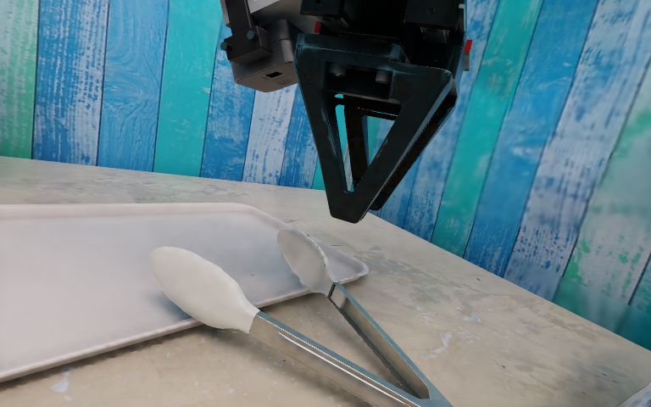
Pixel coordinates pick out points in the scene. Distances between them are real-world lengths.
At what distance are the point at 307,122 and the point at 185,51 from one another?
0.999 feet

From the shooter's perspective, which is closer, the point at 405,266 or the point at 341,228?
the point at 405,266

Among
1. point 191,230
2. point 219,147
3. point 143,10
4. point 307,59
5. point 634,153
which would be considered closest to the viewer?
point 307,59

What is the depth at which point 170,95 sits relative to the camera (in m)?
0.703

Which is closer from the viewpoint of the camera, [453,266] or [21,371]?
[21,371]

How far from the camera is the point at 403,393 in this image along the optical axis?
20.5cm

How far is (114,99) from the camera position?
656 mm

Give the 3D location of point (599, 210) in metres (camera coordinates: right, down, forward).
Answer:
(0.379, 0.010, 0.499)

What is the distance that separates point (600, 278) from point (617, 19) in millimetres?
356

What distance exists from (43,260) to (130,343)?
0.447 ft

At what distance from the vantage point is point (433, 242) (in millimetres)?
728

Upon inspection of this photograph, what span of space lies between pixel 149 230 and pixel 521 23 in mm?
658

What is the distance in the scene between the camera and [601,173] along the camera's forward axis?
50.1 cm

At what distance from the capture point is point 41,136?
61.8 cm

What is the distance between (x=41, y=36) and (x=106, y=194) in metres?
0.305

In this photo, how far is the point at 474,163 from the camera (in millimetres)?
665

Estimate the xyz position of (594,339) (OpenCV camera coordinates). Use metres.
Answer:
(0.292, 0.148, 0.392)

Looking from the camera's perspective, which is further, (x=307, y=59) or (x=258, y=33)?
(x=258, y=33)

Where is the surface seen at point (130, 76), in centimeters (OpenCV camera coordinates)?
(-35.5, -23.1, 66.0)

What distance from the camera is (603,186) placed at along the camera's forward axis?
49.8 centimetres

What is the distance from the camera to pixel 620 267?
475 mm

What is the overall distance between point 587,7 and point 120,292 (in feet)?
2.279

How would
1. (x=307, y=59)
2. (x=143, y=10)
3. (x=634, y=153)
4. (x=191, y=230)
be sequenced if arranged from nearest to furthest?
(x=307, y=59), (x=191, y=230), (x=634, y=153), (x=143, y=10)
